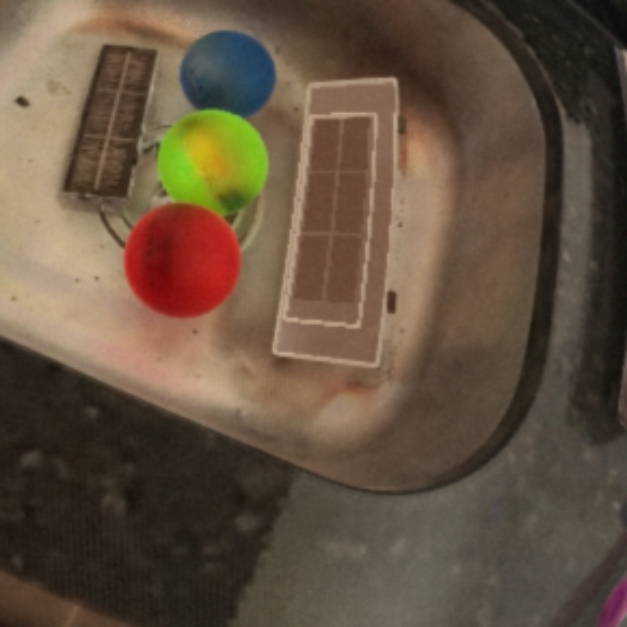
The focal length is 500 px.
The red ball at 197,243 lies at roughly 26 centimeters from the camera.
Seen from the camera, the purple toothbrush at 621,604 lies at a depth of 19 centimeters.
In camera coordinates, pixel 204,305 has a depth of 27 centimeters.
The red ball at 197,243 lies at a distance from the blue ball at 221,85 of about 13 centimeters.
The camera's distance to the blue ball at 221,85 comes out to 31 centimeters.
